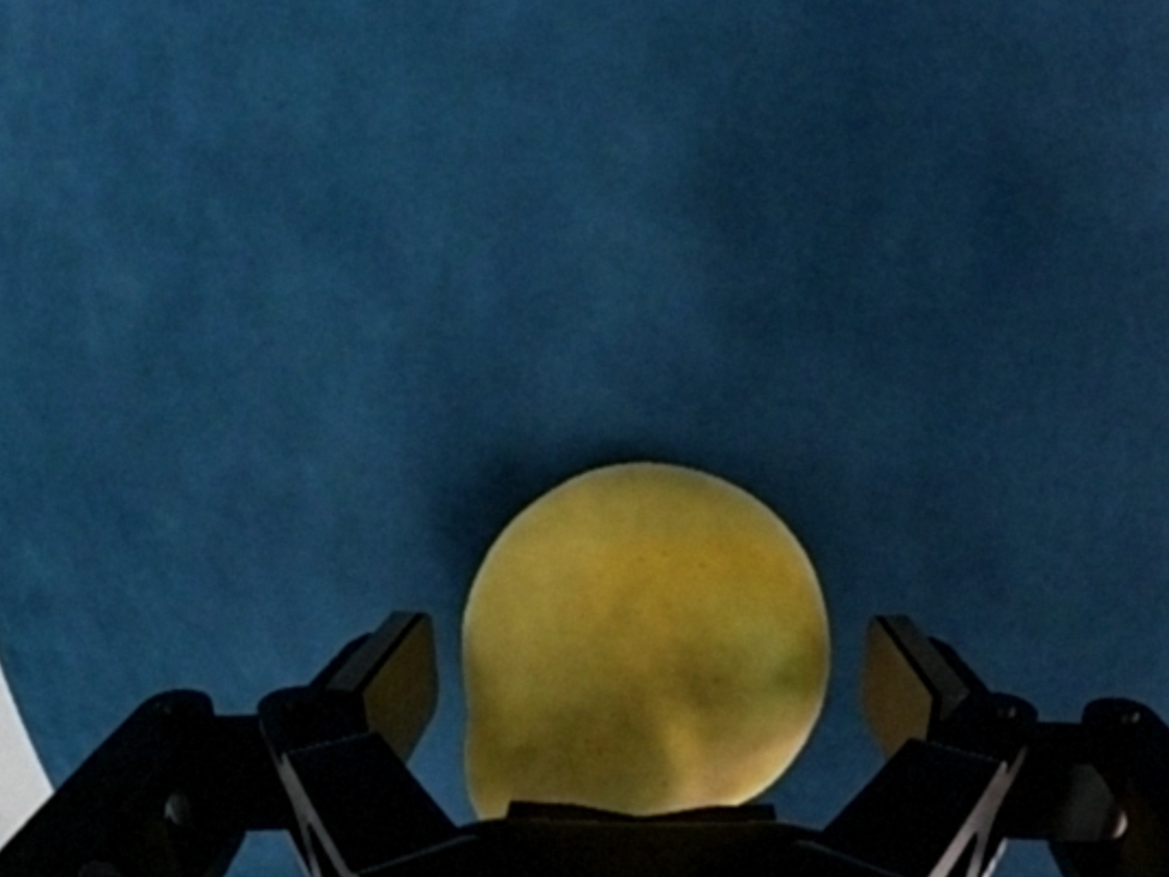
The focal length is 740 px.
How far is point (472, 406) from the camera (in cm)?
16.8
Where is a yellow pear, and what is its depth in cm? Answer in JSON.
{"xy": [655, 594], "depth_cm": 11.5}
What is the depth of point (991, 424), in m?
0.167
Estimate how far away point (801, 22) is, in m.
0.142
